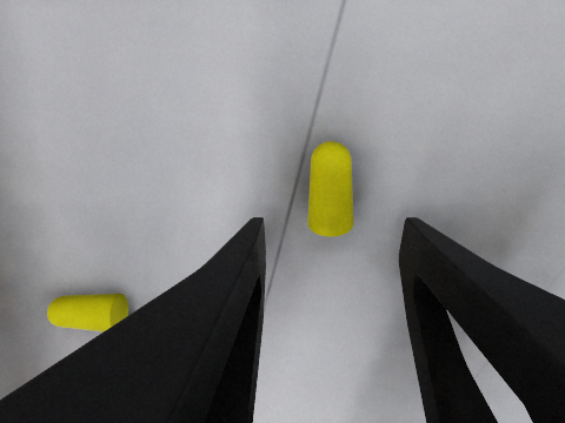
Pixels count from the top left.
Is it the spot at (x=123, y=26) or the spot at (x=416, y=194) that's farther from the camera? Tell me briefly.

That would be the spot at (x=416, y=194).

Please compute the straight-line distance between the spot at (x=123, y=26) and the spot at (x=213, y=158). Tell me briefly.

About 37 mm.

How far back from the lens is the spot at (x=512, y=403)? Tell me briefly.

183 mm.

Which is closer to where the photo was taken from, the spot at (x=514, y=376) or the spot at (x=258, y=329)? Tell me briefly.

I'd say the spot at (x=514, y=376).

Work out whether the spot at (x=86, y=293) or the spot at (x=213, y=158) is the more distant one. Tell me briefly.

The spot at (x=86, y=293) is more distant.

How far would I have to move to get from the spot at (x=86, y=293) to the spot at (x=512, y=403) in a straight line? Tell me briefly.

It comes to 179 mm.

